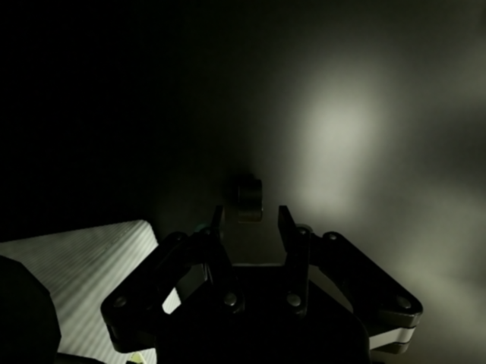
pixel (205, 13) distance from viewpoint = 18 cm
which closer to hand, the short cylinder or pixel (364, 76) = The short cylinder
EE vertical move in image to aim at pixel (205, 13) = Up
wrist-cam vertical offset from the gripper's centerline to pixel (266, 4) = 18 cm up
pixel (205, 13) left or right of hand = Left
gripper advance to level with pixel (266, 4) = 7 cm
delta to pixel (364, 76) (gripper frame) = 12 cm right, 12 cm up, 7 cm forward
